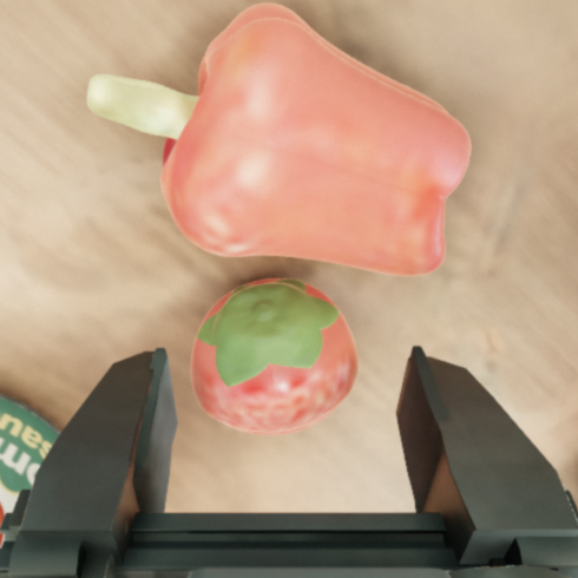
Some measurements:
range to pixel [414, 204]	4.2 inches
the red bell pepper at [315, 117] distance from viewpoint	3.8 inches
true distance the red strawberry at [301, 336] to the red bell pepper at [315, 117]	1.9 inches
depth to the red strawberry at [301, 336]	4.8 inches
